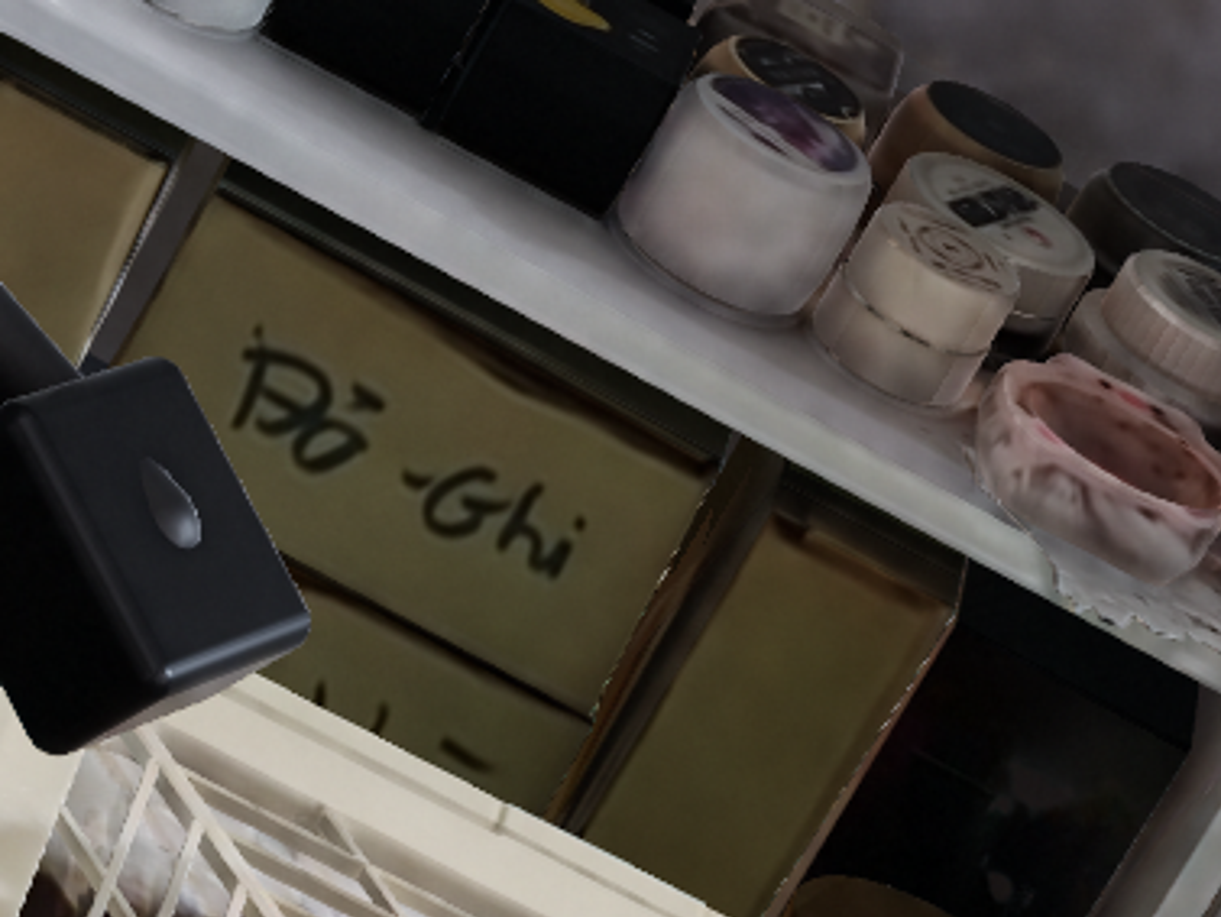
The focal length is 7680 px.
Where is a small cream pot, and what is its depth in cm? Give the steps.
Position in the image: (921, 319)
Edges: (845, 262), (990, 349)
Size in the image = √((990 − 845)² + (349 − 262)²) = 169 px
Actual size ≈ 2.8 cm
Distance = focal length × actual size / size in the image = 7680 × 2.8 / 169 = 127.2 cm
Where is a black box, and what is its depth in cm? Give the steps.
Position in the image: (561, 85)
Edges: (483, 36), (657, 129)
Size in the image = √((657 − 483)² + (129 − 36)²) = 197 px
Actual size ≈ 3.2 cm
Distance = focal length × actual size / size in the image = 7680 × 3.2 / 197 = 124.8 cm
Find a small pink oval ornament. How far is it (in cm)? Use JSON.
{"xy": [1047, 445], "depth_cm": 123.4}
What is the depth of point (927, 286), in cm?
124.6
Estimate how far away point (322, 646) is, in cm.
125.7
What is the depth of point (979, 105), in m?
1.334
